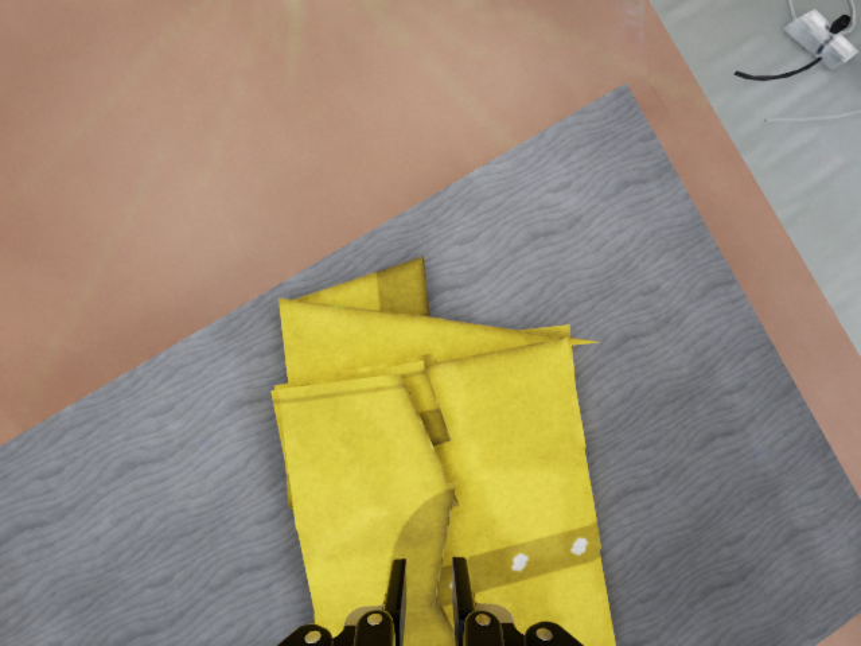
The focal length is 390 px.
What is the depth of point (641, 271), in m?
0.232
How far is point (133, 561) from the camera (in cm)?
20.8
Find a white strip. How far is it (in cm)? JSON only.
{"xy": [811, 37], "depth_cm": 111.4}
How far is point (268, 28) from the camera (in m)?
0.303
